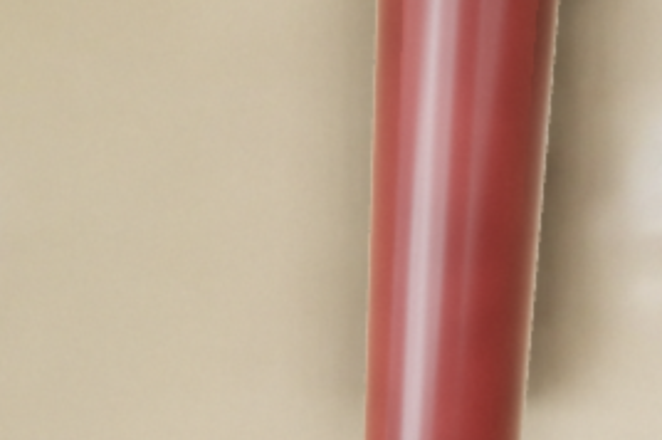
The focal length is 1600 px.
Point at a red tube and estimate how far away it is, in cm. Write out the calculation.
Position in the image: (450, 330)
Endpoints: (370, 193), (542, 199)
Apparent span = √((542 − 370)² + (199 − 193)²) = 172 px
True span ≈ 1.7 cm
Distance = focal length × true span / apparent span = 1600 × 1.7 / 172 = 15.8 cm
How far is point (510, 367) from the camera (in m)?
0.167
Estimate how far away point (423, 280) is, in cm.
16.0
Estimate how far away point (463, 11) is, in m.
0.146
